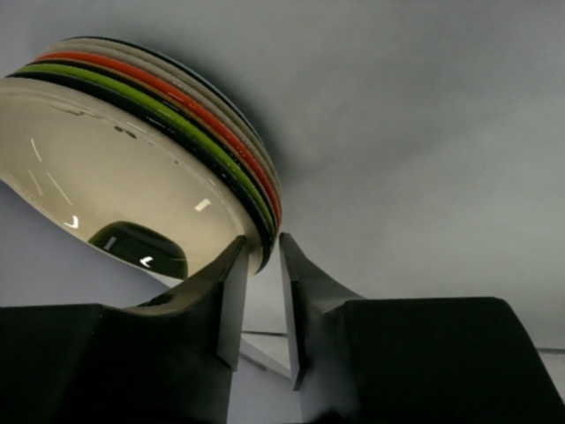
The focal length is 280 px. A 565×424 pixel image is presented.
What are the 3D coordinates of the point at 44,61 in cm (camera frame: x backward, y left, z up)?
(-10.7, 9.0, 5.7)

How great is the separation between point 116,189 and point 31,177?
4.9cm

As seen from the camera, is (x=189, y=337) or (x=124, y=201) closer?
(x=189, y=337)

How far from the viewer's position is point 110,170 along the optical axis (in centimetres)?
14.9

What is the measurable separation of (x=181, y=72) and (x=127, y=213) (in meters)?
0.107

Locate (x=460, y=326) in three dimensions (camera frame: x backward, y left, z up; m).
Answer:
(-0.031, -0.019, -0.013)

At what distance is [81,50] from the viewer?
0.364 feet

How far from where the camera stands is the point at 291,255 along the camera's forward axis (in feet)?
0.360

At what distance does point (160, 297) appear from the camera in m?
0.076

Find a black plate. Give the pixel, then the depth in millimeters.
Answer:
(83, 85), 96 millimeters

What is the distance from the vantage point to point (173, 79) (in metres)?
0.109

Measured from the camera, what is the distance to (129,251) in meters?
0.209

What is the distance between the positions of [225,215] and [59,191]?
0.112 meters

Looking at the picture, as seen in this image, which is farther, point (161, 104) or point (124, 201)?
point (124, 201)

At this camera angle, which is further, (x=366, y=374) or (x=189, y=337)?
(x=189, y=337)

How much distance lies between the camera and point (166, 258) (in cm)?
20.9

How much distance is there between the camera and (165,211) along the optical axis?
16.7 centimetres

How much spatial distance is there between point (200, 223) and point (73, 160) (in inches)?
2.90
